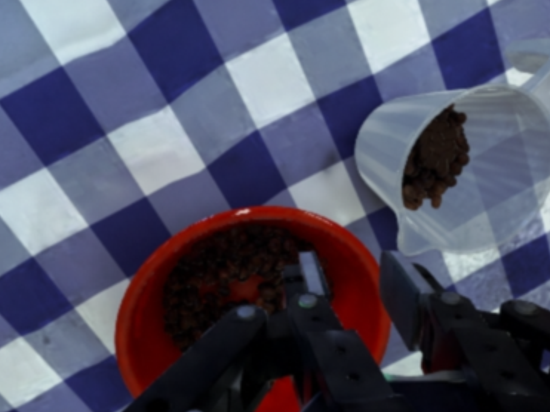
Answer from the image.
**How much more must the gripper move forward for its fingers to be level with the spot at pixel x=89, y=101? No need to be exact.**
Around 0.10 m

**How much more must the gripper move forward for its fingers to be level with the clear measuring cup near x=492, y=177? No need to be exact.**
Around 0.08 m

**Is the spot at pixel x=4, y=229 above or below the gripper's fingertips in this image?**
Above

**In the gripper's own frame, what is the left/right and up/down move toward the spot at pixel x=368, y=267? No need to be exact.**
0.03 m right, 0.03 m down

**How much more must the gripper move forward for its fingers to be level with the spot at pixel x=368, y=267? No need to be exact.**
Around 0.07 m

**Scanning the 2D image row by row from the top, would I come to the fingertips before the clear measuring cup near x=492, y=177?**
No

